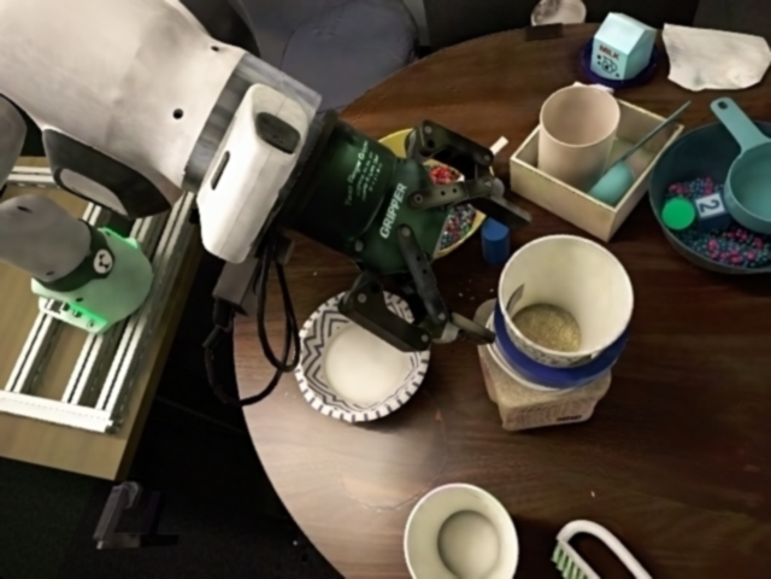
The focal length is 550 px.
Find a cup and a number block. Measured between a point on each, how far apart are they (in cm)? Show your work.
Cup: at (558, 270), depth ≈ 42.0 cm
Number block: at (718, 217), depth ≈ 56.3 cm
Gap in the image plane ≈ 21.8 cm
Depth gap = 56.3 − 42.0 = 14.3 cm
Total distance = √(gap in the image plane² + depth gap²) = √(21.8² + 14.3²) = 26.1 cm
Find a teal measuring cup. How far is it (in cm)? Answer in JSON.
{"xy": [747, 181], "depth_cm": 58.2}
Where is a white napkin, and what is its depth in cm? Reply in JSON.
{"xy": [733, 59], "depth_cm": 67.2}
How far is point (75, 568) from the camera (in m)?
1.697
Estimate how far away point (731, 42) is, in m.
0.687
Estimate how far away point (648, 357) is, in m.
0.556
